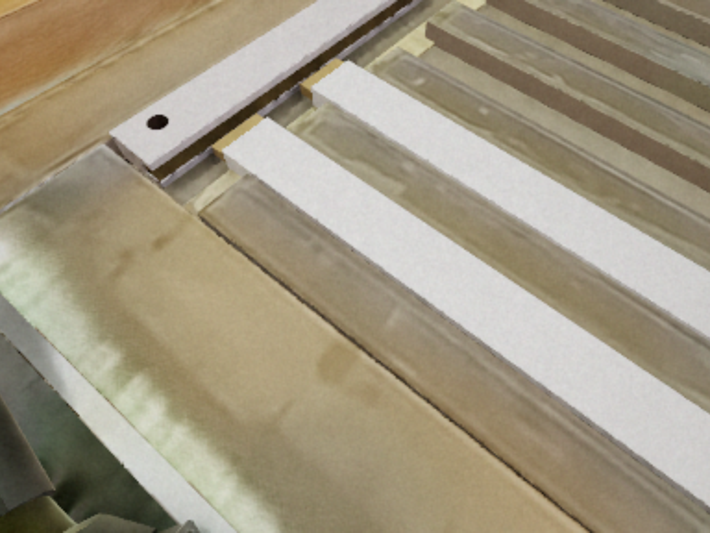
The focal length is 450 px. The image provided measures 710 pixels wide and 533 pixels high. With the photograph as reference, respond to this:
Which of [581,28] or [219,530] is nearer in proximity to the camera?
[219,530]

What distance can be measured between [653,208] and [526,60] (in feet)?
0.281

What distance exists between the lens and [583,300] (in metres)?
0.135

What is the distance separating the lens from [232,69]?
181mm

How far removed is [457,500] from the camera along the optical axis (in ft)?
0.356

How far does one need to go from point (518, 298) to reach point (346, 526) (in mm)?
79

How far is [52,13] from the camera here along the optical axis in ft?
0.557

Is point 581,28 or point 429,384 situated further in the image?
point 581,28

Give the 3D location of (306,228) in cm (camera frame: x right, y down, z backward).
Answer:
(-1.6, -1.3, -15.0)

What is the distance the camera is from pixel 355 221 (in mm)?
148

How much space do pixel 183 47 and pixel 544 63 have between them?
6.07 inches

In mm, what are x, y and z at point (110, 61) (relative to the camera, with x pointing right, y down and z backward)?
(-99, -83, -188)

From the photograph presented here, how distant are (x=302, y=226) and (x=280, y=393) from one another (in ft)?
0.181

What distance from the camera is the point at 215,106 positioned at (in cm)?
17.1

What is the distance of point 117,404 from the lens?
4.81 inches

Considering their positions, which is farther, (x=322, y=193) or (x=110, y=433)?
(x=322, y=193)

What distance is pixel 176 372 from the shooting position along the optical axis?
0.126 m

